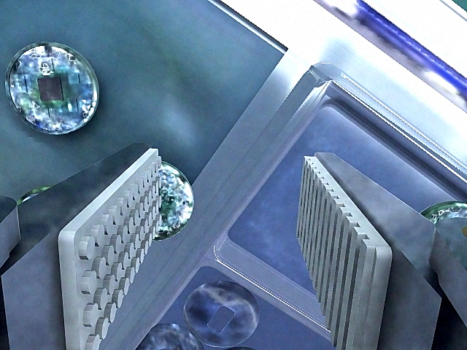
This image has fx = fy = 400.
To pick up the round disc at pixel column 194, row 313, how wide is it across (millimetres)? Answer in JSON. -> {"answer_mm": 28}
